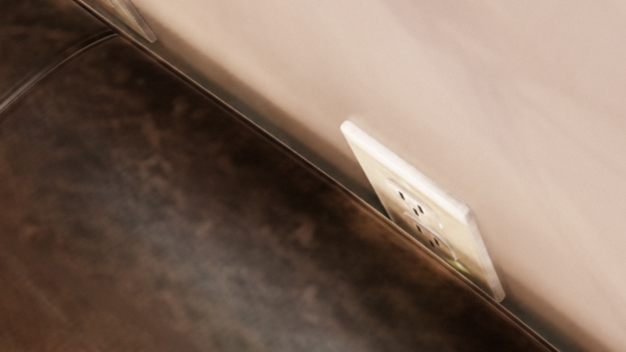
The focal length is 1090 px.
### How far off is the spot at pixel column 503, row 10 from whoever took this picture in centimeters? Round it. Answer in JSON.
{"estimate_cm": 30}

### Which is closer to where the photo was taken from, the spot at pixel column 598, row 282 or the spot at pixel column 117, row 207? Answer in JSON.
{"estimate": "spot at pixel column 598, row 282"}

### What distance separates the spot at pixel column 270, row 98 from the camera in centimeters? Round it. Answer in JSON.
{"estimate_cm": 62}

